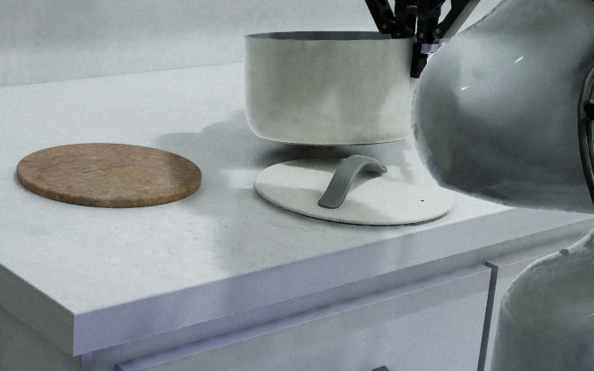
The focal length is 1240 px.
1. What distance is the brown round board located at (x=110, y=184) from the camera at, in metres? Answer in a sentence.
Relative to the camera, the brown round board located at (x=110, y=184) sits at a depth of 1.20 m.
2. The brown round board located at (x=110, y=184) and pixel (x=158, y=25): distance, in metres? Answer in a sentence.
The real-world distance between the brown round board located at (x=110, y=184) and pixel (x=158, y=25) is approximately 0.54 m.
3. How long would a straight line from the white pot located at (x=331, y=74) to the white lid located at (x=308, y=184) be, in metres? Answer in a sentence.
A straight line from the white pot located at (x=331, y=74) to the white lid located at (x=308, y=184) would be 0.12 m long.
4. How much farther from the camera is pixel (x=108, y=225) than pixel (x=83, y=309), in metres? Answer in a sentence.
The additional distance from the camera to pixel (x=108, y=225), beyond pixel (x=83, y=309), is 0.18 m.
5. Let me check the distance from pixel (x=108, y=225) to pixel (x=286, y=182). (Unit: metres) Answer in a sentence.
Pixel (x=286, y=182) lies at a distance from pixel (x=108, y=225) of about 0.22 m.
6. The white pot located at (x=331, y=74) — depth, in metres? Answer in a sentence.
As far as I can tell, the white pot located at (x=331, y=74) is 1.27 m from the camera.
